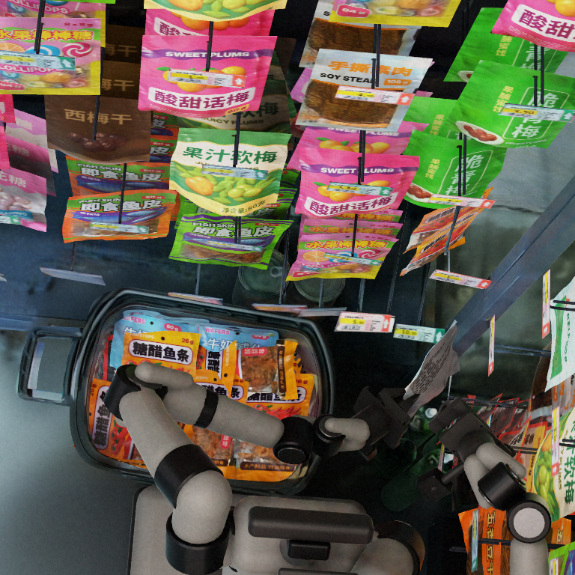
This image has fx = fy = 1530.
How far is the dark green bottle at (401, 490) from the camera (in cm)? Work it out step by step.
True size ≈ 6.3 cm
Edges: (392, 479), (411, 502)
Apparent size = √((411 − 392)² + (502 − 479)²) = 30 px
Depth = focal length × true size / apparent size = 1530 × 6.3 / 30 = 321.3 cm
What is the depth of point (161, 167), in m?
2.598
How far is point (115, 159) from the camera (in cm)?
250.0
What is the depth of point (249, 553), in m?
2.279
